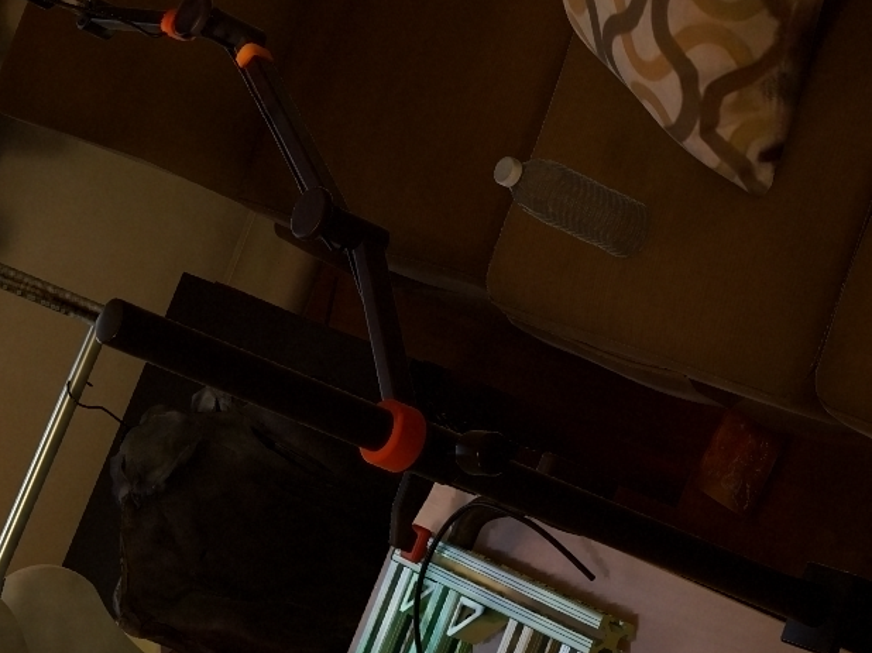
I'm about to grab the plastic water bottle @ (586,213). How wide is it?
(1) 9 cm
(2) 6 cm
-> (2) 6 cm
